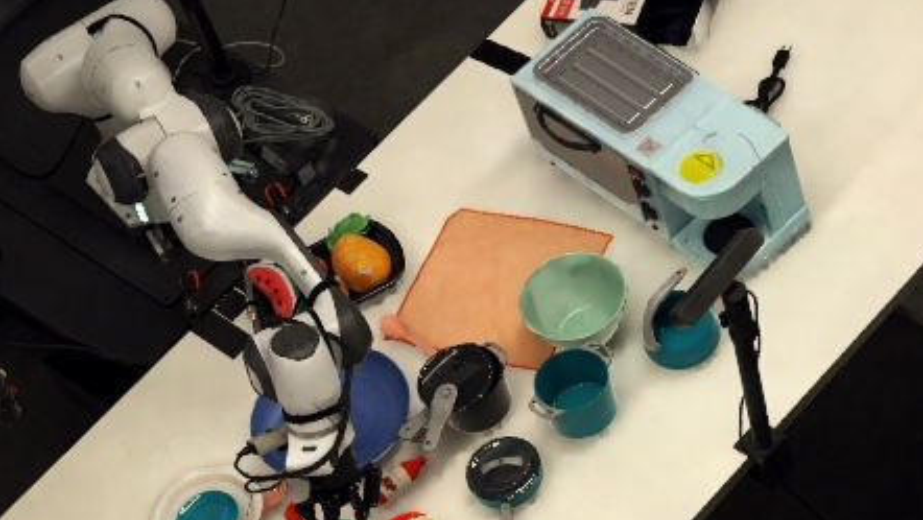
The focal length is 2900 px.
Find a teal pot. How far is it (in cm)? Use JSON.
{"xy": [577, 376], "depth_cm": 432.6}
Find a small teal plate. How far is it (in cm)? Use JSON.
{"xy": [195, 518], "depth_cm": 432.8}
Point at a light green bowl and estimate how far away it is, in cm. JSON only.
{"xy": [569, 293], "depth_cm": 441.1}
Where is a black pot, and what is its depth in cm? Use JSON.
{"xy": [489, 416], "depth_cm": 429.0}
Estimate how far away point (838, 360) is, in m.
4.278
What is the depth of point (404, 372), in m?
4.423
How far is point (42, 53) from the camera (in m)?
4.435
